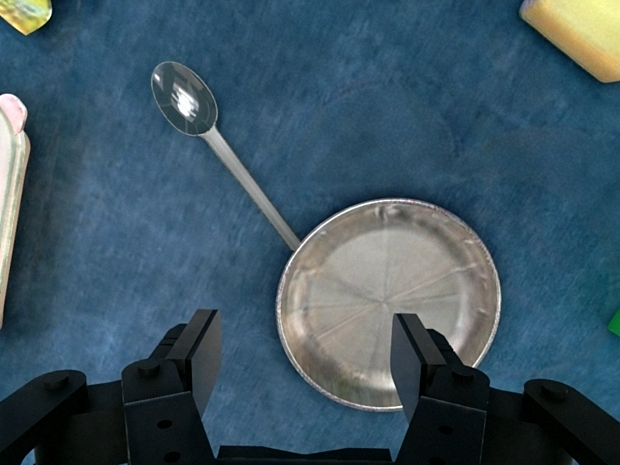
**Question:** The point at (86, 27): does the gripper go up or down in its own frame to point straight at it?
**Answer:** Up

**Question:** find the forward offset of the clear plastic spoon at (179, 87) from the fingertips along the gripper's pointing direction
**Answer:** About 143 mm

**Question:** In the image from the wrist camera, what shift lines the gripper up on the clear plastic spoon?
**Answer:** 74 mm left, 91 mm up

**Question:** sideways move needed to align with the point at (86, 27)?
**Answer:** 126 mm left

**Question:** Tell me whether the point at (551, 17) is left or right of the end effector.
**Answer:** Right

